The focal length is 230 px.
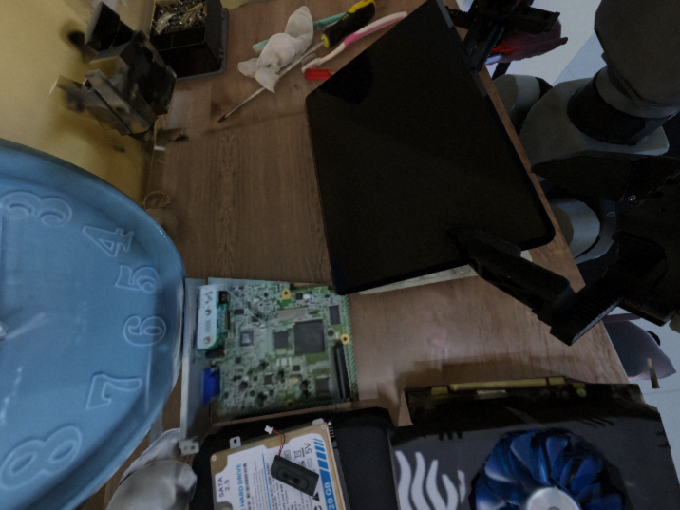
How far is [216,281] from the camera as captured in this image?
10.07 inches

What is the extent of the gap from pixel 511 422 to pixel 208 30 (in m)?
0.556

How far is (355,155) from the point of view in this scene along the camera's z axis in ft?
0.761

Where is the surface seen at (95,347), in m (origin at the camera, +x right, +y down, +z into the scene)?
(-0.192, 0.072, 0.180)

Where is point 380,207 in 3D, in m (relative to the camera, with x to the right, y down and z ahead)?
(0.036, -0.043, 0.207)

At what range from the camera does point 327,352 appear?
0.744ft

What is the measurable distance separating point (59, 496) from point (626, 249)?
13.39 inches

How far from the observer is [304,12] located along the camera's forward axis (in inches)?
13.56

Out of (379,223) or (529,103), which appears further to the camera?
(529,103)

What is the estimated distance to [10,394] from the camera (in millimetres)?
144

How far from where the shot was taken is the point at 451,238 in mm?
169

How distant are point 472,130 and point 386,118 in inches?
3.17

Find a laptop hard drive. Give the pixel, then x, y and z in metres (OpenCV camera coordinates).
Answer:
(239, 494), at (-0.075, 0.179, 0.173)

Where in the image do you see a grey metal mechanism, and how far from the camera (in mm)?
[137, 70], 259 mm

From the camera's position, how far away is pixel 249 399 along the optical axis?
0.728 feet

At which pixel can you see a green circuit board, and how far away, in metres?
[241,340], 0.236 metres

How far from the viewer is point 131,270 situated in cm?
21.3

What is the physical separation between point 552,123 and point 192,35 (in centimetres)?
51.9

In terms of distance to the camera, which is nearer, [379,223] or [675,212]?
[675,212]

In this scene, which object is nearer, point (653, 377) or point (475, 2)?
point (653, 377)

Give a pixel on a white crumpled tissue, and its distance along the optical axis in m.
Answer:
(259, 66), 0.335 m

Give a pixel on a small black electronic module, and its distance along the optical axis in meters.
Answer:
[295,477], 0.168 meters
